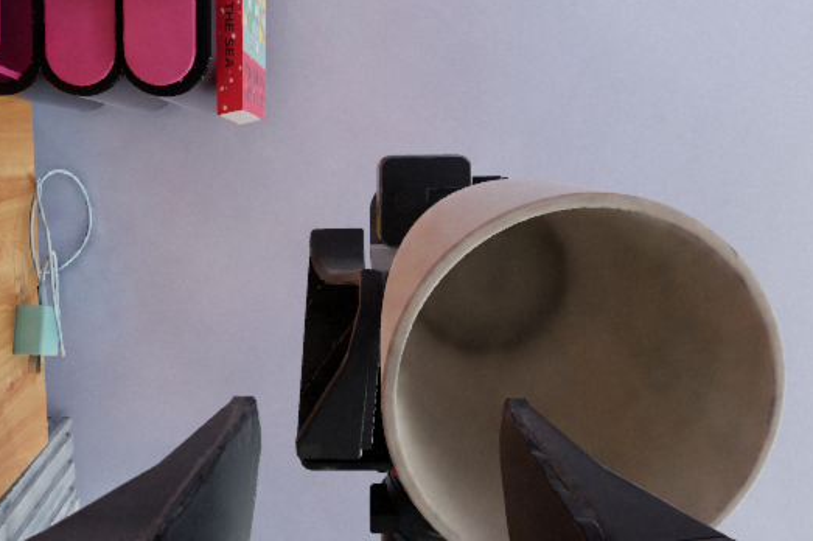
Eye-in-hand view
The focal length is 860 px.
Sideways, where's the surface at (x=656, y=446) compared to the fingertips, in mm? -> right: 65mm
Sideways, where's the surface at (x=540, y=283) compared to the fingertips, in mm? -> right: 51mm
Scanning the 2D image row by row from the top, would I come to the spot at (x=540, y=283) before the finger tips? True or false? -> true
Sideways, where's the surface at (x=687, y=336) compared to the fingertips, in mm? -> right: 72mm
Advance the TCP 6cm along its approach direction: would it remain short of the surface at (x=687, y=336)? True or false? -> false
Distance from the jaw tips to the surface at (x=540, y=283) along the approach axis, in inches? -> approx. 3.8in
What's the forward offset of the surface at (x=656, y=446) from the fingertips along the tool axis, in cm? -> approx. 2.3cm
